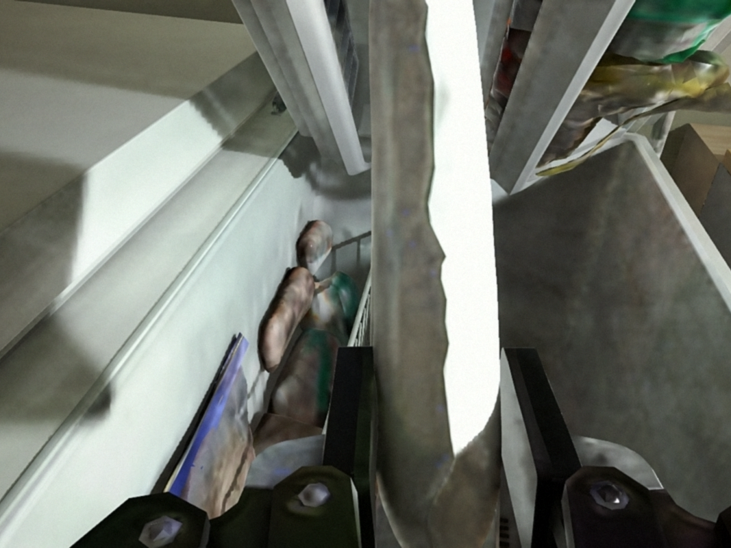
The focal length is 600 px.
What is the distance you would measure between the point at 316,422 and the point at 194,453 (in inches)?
9.73

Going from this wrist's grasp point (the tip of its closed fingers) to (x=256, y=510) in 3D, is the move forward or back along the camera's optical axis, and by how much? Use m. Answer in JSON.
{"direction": "back", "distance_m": 0.040}

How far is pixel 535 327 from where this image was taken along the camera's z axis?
89.9cm

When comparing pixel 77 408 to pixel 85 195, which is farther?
pixel 85 195

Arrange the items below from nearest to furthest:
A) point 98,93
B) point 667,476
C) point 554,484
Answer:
point 554,484
point 667,476
point 98,93

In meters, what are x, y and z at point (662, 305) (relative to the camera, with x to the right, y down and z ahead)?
(0.289, 0.031, 0.572)

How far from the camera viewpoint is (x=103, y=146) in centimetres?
44.1

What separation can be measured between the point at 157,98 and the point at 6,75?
0.15 meters

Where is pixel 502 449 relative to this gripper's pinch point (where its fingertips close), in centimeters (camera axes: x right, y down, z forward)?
(1.3, 1.3, -0.5)

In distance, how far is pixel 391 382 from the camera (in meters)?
0.10

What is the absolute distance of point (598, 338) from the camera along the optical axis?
29.80 inches

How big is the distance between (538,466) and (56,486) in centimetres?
29.9

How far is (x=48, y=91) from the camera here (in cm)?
53.6

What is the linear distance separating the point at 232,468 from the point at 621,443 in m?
0.40

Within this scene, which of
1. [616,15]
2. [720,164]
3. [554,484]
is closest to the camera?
[554,484]

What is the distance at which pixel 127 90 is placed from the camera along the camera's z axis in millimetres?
550

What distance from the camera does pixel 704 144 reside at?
0.78 meters

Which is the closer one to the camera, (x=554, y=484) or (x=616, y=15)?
(x=554, y=484)

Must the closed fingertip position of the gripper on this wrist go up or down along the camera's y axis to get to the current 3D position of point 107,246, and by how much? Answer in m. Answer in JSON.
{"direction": "up", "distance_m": 0.042}

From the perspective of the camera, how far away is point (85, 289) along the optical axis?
17.13 inches

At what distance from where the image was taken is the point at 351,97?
65.9 centimetres

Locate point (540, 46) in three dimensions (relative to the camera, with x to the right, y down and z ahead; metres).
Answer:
(0.108, -0.140, 0.365)

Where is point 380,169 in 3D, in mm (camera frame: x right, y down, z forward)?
(3, -20, 117)

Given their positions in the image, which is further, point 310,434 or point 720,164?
point 720,164

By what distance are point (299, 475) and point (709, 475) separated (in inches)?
18.06

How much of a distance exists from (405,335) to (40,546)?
291mm

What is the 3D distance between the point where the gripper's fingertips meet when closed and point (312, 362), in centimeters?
60.5
